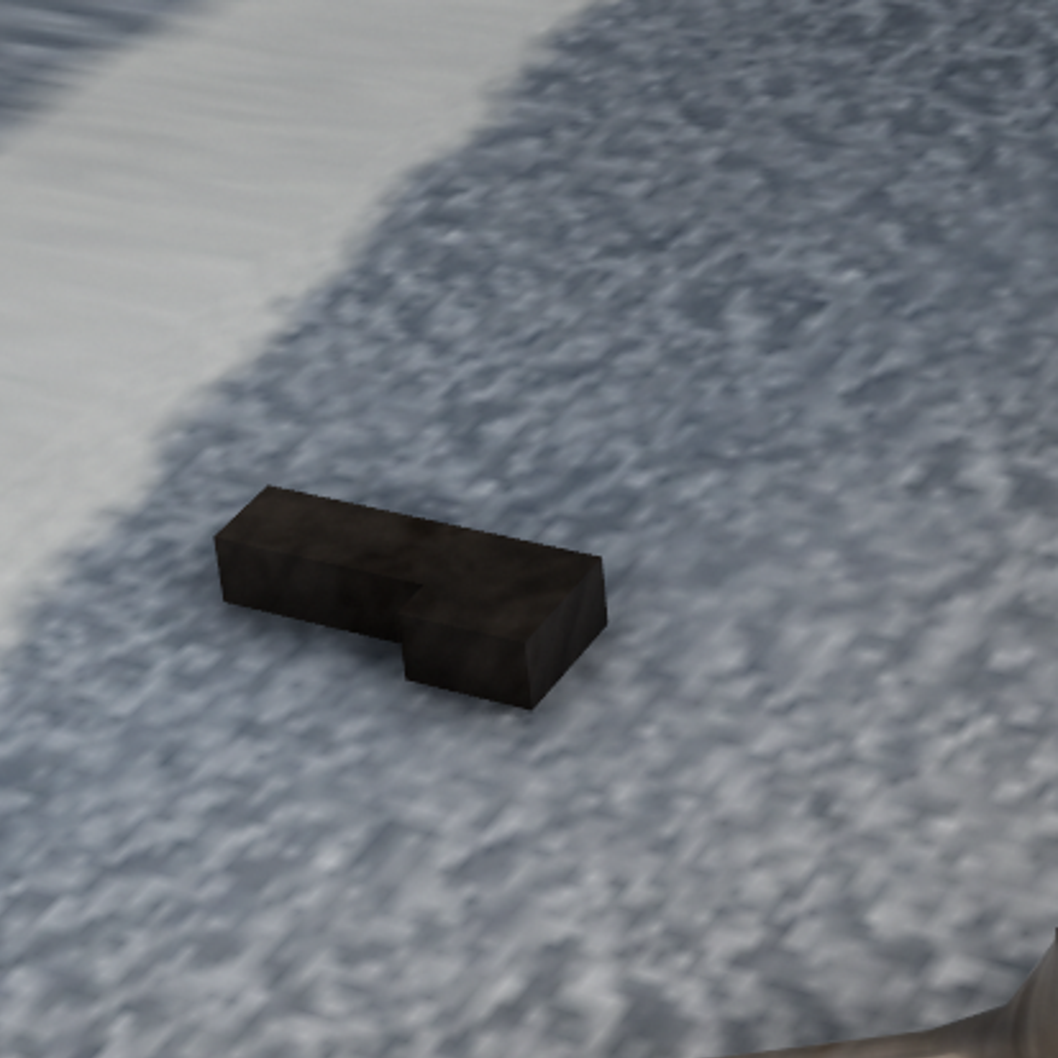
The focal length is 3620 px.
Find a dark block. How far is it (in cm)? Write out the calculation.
Location: (436, 595)
Endpoints: (217, 558), (594, 639)
Apparent size = √((594 - 217)² + (639 - 558)²) = 386 px
True size ≈ 4.5 cm
Depth = focal length × true size / apparent size = 3620 × 4.5 / 386 = 42.2 cm
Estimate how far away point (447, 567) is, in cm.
40.4
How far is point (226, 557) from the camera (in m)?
0.42
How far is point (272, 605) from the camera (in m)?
0.42
